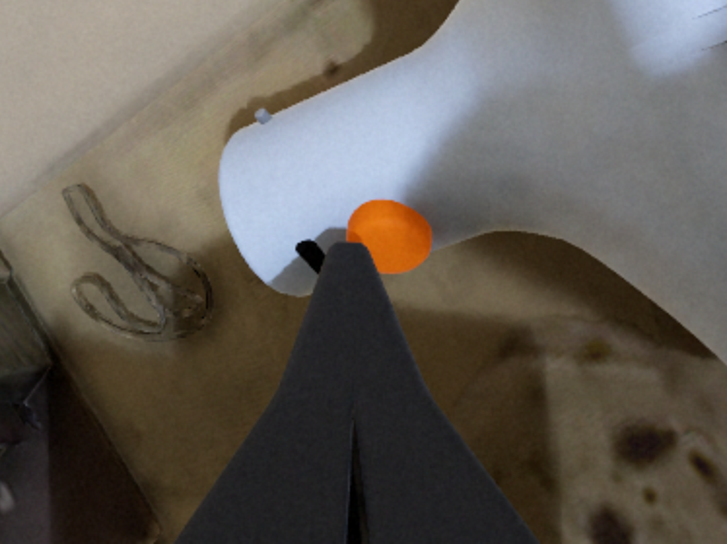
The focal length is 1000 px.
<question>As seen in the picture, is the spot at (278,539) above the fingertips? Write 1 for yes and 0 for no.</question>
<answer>0</answer>
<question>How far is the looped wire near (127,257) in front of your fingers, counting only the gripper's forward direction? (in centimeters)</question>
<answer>7.2</answer>
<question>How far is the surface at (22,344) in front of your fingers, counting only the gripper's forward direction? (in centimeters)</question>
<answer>6.2</answer>
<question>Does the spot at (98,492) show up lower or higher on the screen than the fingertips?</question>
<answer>lower</answer>
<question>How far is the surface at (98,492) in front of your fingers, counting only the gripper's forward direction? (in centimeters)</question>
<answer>3.2</answer>
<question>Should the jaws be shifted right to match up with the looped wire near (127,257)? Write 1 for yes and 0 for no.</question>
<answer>0</answer>
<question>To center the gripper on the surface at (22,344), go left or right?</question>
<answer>left</answer>
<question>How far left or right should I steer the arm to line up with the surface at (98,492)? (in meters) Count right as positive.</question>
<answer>-0.059</answer>
